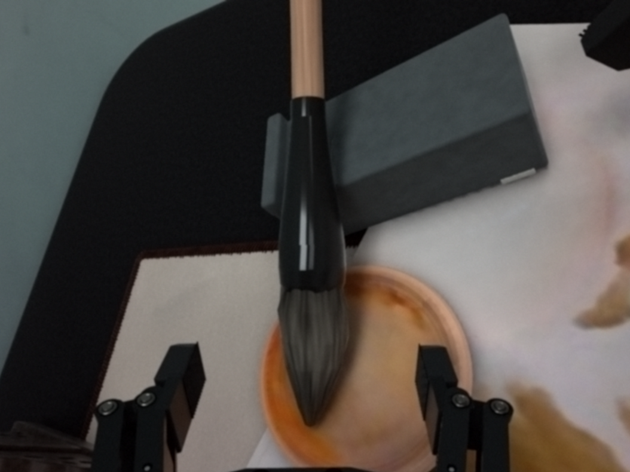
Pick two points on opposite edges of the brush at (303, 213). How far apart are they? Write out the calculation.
True size ≈ 2.5 cm
Edge pixels: (281, 214), (339, 212)
Size in pixels = sqrt((339 - 281)^2 + (214 - 212)^2) = 58 px
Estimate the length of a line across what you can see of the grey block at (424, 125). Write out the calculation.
True size ≈ 6.5 cm
Edge pixels: (404, 62), (449, 199)
Size in pixels = sqrt((449 - 404)^2 + (199 - 62)^2) = 144 px
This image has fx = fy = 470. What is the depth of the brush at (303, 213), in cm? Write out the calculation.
Depth = focal length * true size / size in pixels = 470 * 2.5 / 58 = 20.3 cm
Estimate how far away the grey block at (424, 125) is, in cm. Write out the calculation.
Depth = focal length * true size / size in pixels = 470 * 6.5 / 144 = 21.2 cm
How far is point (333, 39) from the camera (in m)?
0.312
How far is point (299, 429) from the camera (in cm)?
22.1
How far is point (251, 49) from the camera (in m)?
0.359
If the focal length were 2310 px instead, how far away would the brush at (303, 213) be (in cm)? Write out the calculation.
Depth = focal length * true size / size in pixels = 2310 * 2.5 / 58 = 99.6 cm
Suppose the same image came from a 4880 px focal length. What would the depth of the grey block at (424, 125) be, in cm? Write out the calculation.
Depth = focal length * true size / size in pixels = 4880 * 6.5 / 144 = 220.3 cm
